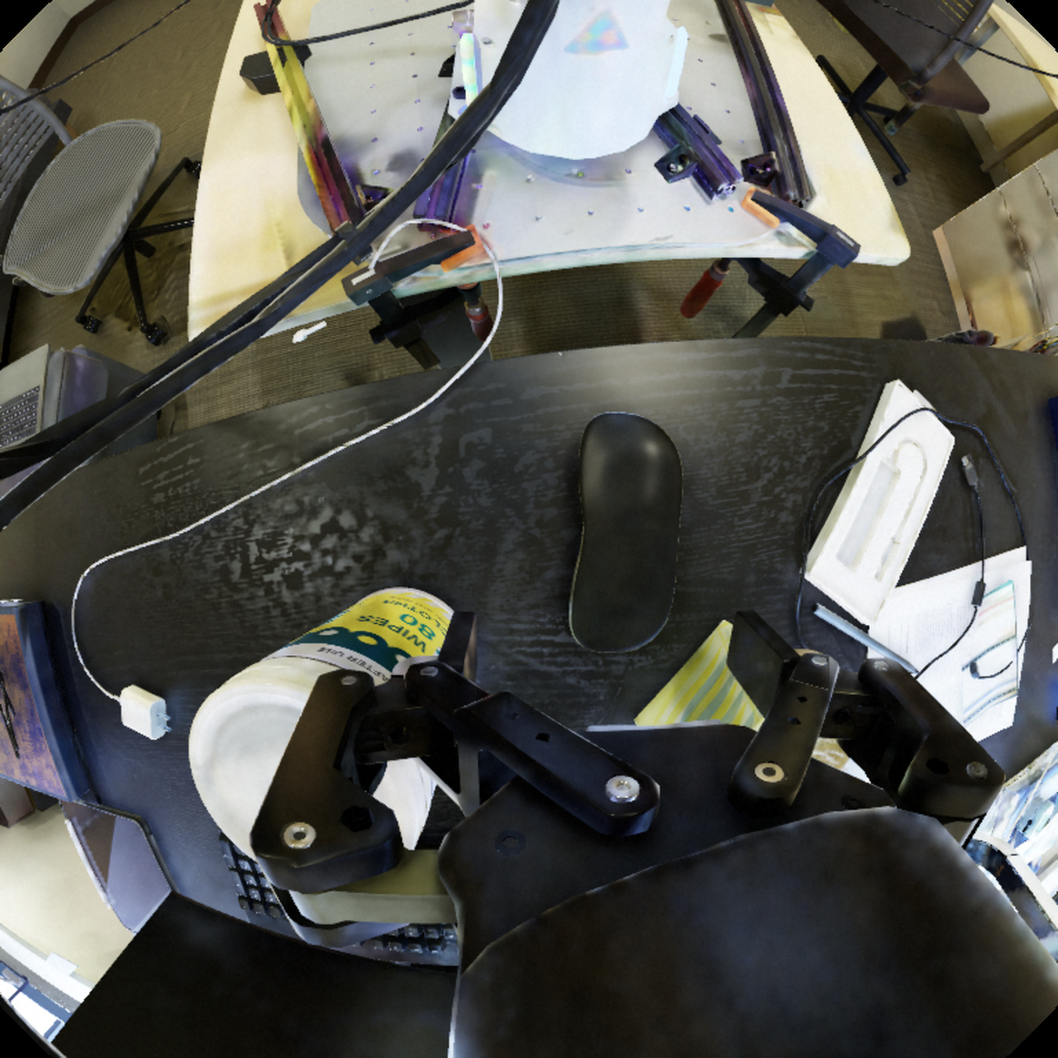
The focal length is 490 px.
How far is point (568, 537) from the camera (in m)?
0.365
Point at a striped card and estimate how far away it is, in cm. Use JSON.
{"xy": [999, 604], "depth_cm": 36.0}
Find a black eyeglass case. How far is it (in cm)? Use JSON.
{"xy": [638, 462], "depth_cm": 31.7}
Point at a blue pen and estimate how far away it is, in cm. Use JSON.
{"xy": [816, 608], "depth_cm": 36.1}
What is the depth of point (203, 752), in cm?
16.0
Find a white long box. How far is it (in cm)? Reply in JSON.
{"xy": [880, 532], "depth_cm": 35.1}
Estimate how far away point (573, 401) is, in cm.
36.0
